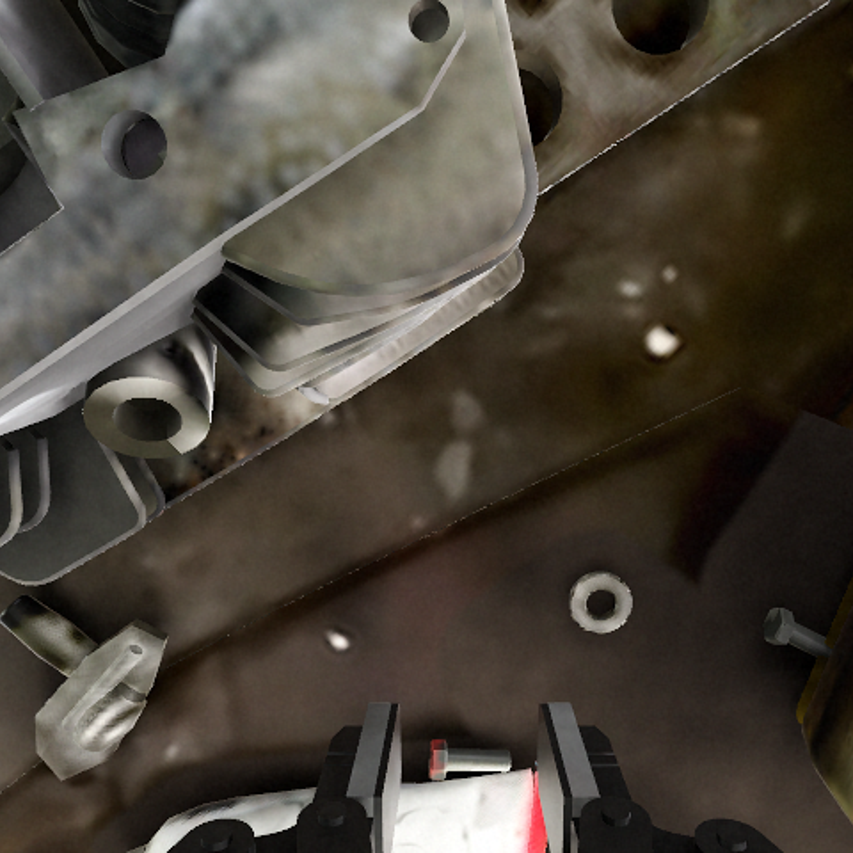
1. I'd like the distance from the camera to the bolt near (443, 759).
Around 0.199 meters.
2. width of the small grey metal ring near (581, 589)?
Probably around 0.015 meters.
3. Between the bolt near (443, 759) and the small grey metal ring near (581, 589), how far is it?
About 0.053 meters apart.
